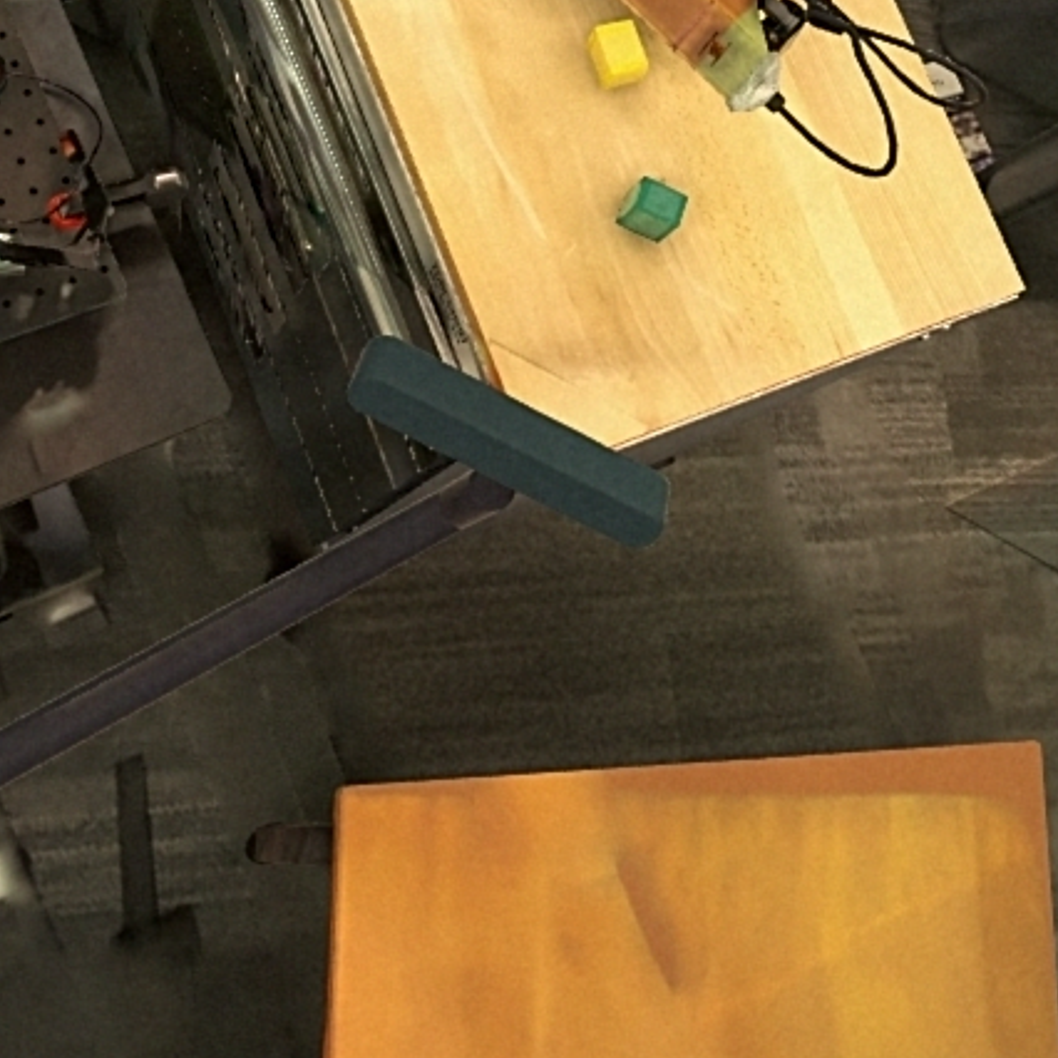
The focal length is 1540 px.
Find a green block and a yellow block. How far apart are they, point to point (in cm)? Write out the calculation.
Green block: pixel (642, 202), depth ≈ 111.3 cm
Yellow block: pixel (627, 50), depth ≈ 115.0 cm
Gap across the image ≈ 11.7 cm
Depth gap = 115.0 − 111.3 = 3.7 cm
Total distance = √(gap across the image² + depth gap²) = √(11.7² + 3.7²) = 12.3 cm
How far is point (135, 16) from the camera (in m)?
1.765
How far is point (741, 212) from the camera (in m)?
1.182
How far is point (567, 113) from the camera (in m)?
1.160
